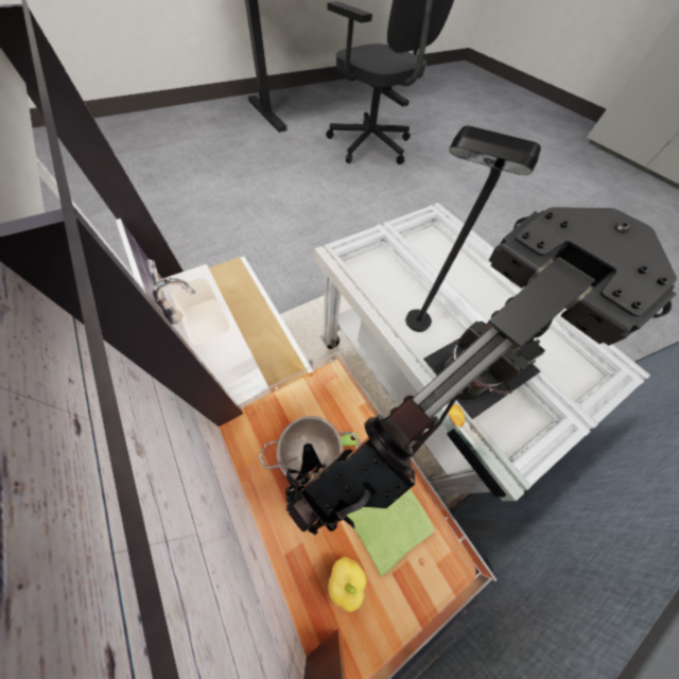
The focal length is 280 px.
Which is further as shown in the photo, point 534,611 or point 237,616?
point 534,611

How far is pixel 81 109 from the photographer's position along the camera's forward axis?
43.3 centimetres

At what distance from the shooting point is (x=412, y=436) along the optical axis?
0.21 m

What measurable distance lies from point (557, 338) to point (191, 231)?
1.65 meters

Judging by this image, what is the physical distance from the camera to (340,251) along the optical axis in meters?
0.71

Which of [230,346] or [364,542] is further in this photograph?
[230,346]

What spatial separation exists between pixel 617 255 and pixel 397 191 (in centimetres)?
184.0

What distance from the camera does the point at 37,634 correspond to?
89 mm

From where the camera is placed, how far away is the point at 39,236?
153mm

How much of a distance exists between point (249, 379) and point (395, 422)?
0.36 meters

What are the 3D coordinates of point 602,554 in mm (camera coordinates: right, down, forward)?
(315, 258, 334)

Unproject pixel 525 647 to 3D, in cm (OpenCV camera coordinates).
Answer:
(19.2, 31.7, 28.7)

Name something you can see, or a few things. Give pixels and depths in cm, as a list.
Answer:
- yellow bell pepper [341,589]: 34.0 cm

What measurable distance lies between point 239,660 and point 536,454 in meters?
0.50

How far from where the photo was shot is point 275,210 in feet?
5.30

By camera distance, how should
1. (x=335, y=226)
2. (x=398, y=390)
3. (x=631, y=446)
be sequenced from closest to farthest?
1. (x=631, y=446)
2. (x=398, y=390)
3. (x=335, y=226)

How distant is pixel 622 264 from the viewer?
18.5 cm

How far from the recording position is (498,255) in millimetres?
217
